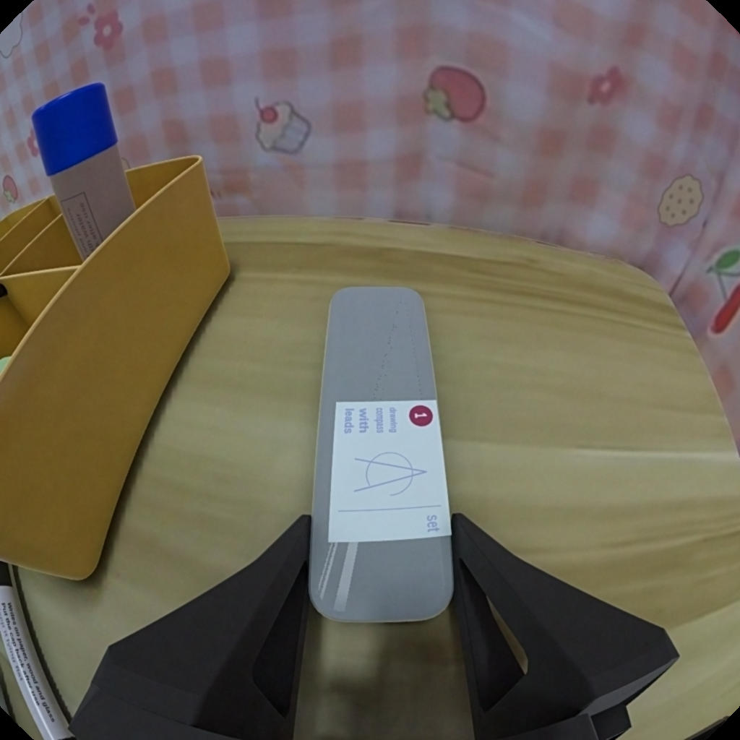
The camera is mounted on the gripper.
Estimate the distance from the camera to the grey pencil case @ column 363, row 447.
Roughly 4.4 inches

How far does the camera sit from the spot at pixel column 339, row 682?
Roughly 3.3 inches

distance camera the spot at pixel column 637, row 311
Roughly 7.7 inches

